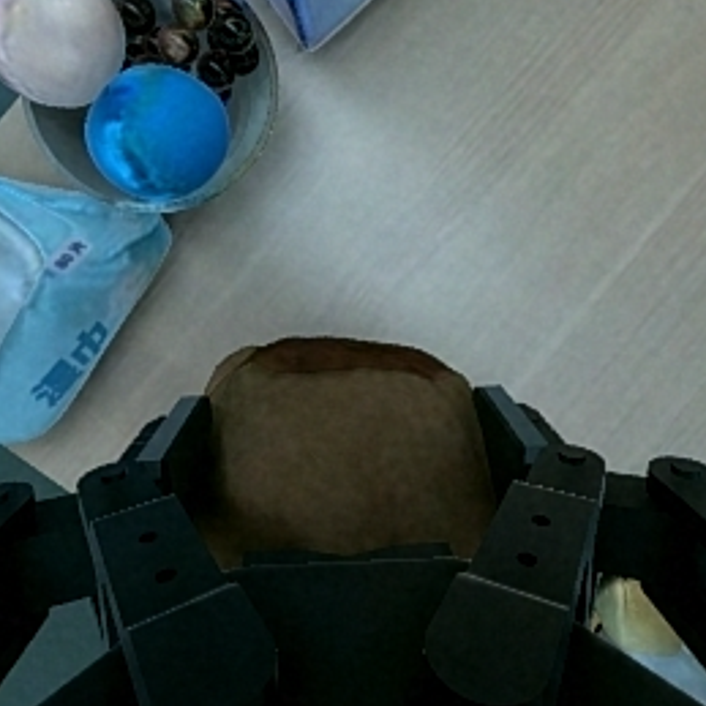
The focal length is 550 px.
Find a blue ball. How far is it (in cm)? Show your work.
Position in the image: (126, 132)
Edge pixels: (109, 182), (206, 84)
Size in the image = √((206 − 109)² + (182 − 84)²) = 138 px
True size ≈ 6.3 cm
Depth = focal length × true size ÷ size in the image = 550 × 6.3 ÷ 138 = 25.1 cm
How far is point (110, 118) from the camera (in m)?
0.235
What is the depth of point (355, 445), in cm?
12.3
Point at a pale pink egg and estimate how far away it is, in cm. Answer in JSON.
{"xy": [34, 23], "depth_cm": 21.4}
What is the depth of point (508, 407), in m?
0.130
